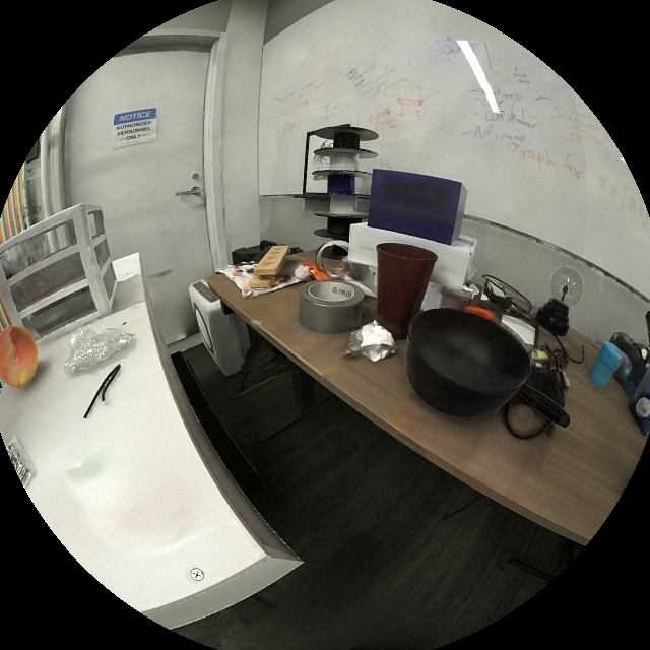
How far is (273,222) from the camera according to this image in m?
1.349

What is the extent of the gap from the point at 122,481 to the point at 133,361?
0.422 feet

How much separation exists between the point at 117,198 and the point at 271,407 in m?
1.474

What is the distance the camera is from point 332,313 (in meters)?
0.342

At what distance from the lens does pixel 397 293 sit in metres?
0.303

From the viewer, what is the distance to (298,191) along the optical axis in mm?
1080

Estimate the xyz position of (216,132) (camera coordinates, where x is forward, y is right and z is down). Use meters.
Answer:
(0.954, -0.635, -1.130)

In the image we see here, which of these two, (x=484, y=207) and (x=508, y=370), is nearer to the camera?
(x=508, y=370)

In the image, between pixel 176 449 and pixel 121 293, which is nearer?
pixel 176 449

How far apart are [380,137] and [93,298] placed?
957 mm

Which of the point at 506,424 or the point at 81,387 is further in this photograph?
the point at 506,424

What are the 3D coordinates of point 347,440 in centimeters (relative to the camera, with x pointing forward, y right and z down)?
(95.0, 10.0, 50.7)

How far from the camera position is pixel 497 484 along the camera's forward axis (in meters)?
0.147

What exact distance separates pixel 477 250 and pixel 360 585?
3.804 feet

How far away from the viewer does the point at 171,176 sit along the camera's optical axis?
1.001 meters

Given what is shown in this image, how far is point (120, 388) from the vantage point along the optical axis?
145 mm

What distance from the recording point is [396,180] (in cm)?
31.7
